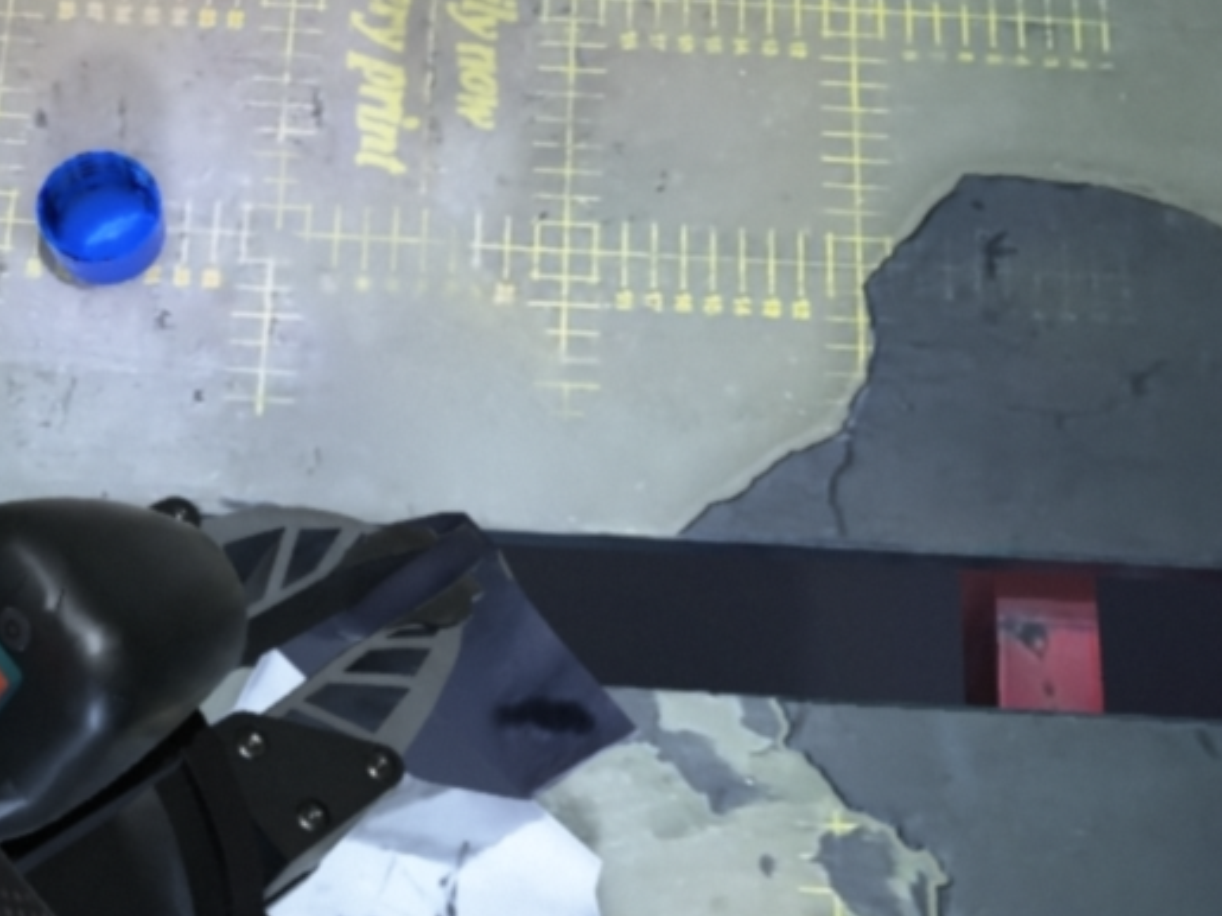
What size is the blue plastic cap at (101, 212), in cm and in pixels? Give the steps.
True size ≈ 4.4 cm
Edges: (73, 156), (133, 277)
Size in the image = √((133 - 73)² + (277 - 156)²) = 135 px
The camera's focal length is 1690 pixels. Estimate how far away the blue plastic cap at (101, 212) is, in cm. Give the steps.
Depth = focal length · true size / size in the image = 1690 · 4.4 / 135 = 55.1 cm
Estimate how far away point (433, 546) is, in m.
0.33
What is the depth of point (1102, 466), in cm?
56.0
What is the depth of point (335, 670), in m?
0.29
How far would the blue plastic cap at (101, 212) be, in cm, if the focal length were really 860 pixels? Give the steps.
Depth = focal length · true size / size in the image = 860 · 4.4 / 135 = 28.0 cm
